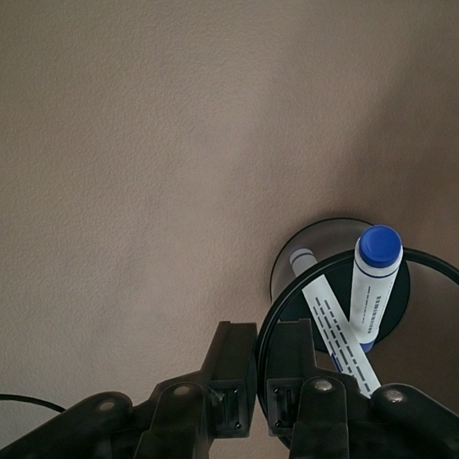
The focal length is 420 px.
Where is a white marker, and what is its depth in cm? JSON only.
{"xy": [376, 259], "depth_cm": 11.4}
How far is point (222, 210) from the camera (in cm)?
24.0
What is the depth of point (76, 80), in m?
0.229
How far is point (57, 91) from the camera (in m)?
0.229
